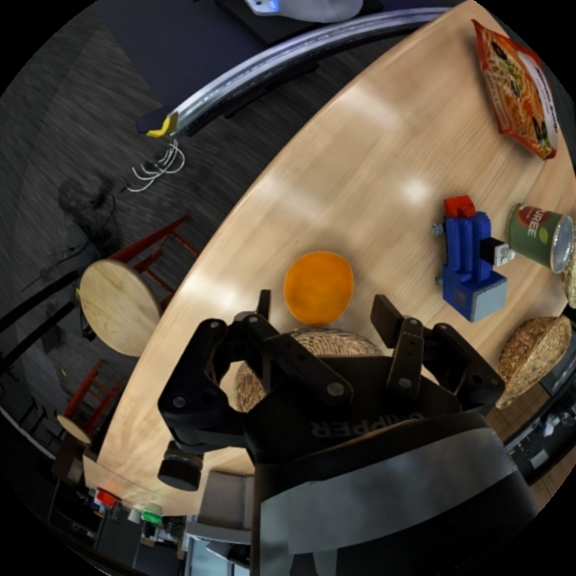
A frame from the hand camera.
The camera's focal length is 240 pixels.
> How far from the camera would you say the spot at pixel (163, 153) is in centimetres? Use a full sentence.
The spot at pixel (163, 153) lies at roughly 97.7 cm from the camera.
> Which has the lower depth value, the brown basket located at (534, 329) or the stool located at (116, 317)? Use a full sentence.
Comparing the brown basket located at (534, 329) and the stool located at (116, 317), the smaller distance from the camera belongs to the brown basket.
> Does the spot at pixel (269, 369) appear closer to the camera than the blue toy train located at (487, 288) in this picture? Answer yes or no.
yes
